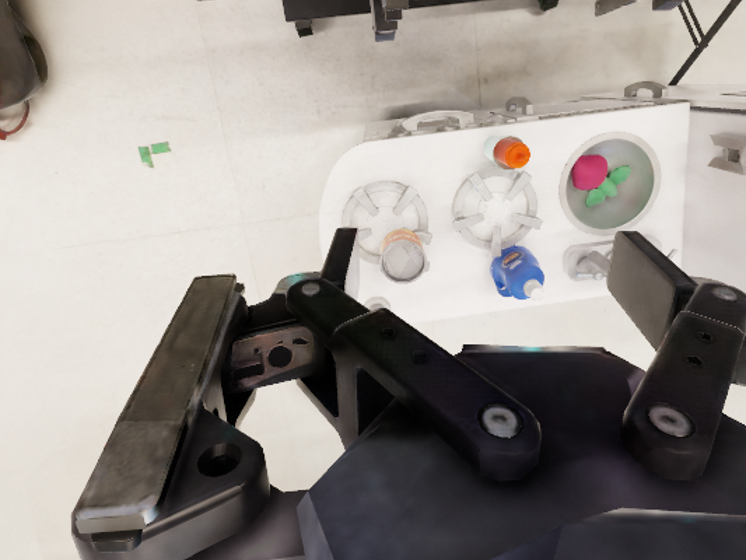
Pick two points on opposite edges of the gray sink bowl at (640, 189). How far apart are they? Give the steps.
Physical size ≈ 16.4 cm
Edge pixels: (609, 131), (609, 235)
Size in the image = 235 − 131 = 104 px
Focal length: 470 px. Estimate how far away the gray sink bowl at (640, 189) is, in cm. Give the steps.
Depth = focal length × physical size / size in the image = 470 × 16.4 / 104 = 74.1 cm
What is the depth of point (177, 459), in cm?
6.6
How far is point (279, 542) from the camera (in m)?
0.066
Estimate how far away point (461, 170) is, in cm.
71.1
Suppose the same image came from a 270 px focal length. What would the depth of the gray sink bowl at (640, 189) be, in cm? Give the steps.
Depth = focal length × physical size / size in the image = 270 × 16.4 / 104 = 42.6 cm
